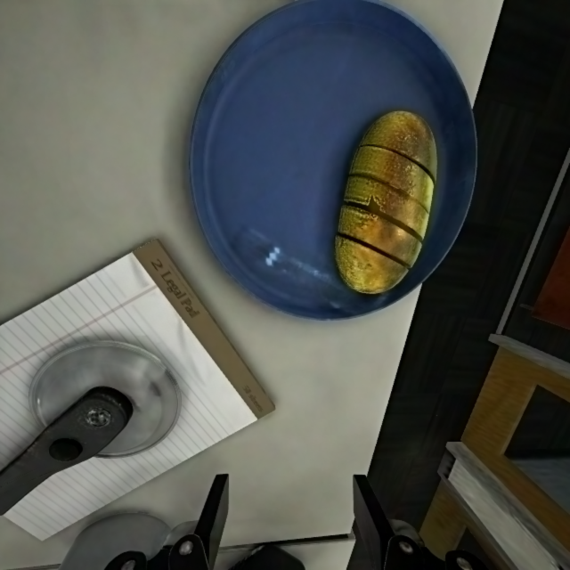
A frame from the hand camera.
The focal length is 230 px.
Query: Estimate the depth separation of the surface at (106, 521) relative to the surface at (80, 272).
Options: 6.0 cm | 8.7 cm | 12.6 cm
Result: 6.0 cm
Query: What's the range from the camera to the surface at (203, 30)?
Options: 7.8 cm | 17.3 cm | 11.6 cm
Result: 17.3 cm
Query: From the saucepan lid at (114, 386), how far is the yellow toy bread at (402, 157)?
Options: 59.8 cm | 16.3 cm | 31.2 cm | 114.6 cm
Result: 31.2 cm
